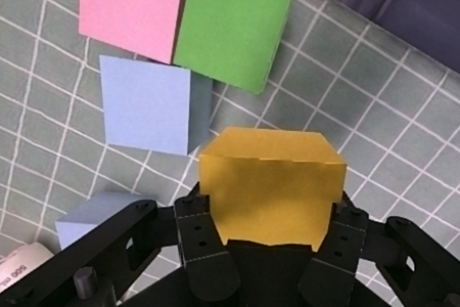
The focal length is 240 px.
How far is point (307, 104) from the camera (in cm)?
25.7
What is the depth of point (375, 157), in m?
0.272
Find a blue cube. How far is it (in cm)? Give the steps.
Position in the image: (158, 115)
Opposite edges: (145, 149), (159, 63)
Span in pixels = sqrt((159 - 145)**2 + (149 - 63)**2) = 87 px
Physical span ~ 7.0 cm
Distance = focal length * physical span / span in pixels = 240 * 7.0 / 87 = 19.3 cm
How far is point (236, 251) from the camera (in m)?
0.082
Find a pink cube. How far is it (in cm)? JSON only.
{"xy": [134, 4], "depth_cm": 17.0}
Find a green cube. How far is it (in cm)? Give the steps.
Position in the image: (233, 52)
Opposite edges: (184, 9), (280, 41)
Span in pixels = sqrt((280 - 184)**2 + (41 - 9)**2) = 101 px
Physical span ~ 7.2 cm
Distance = focal length * physical span / span in pixels = 240 * 7.2 / 101 = 17.1 cm
